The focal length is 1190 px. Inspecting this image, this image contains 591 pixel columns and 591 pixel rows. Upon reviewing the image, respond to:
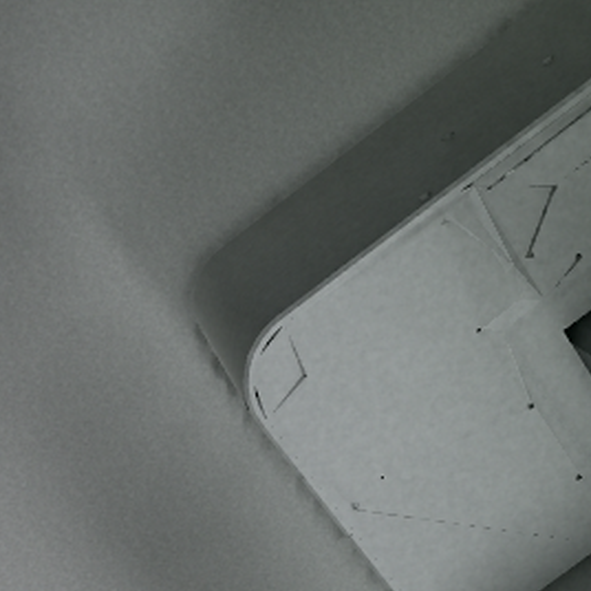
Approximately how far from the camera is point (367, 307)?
730 mm

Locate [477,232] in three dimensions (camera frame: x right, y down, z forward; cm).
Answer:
(11.0, -3.8, 73.7)

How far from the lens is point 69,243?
91.5cm

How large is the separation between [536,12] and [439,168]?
204 millimetres

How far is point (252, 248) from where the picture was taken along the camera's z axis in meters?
0.85

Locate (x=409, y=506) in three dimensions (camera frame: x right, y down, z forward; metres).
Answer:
(0.074, 0.137, 0.773)

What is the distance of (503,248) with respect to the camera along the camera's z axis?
0.74 metres

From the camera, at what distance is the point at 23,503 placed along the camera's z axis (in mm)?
960

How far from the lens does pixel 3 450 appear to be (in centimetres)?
94.4

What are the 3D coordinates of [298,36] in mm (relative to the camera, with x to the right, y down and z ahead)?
(2, -195, 918)

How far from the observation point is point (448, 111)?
0.83 meters

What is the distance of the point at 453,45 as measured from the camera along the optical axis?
0.95m

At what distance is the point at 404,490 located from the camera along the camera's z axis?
0.77 meters

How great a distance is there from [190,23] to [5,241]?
0.21 metres

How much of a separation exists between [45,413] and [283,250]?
0.883 ft
